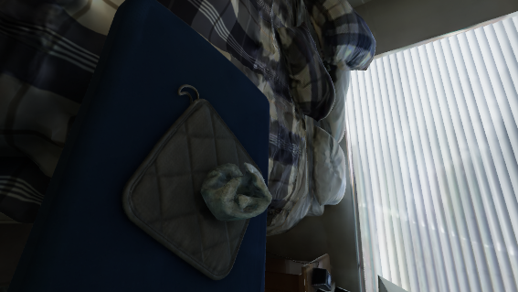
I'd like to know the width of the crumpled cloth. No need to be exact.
8 centimeters
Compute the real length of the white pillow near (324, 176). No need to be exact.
37 centimeters
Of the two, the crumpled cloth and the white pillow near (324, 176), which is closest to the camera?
the crumpled cloth
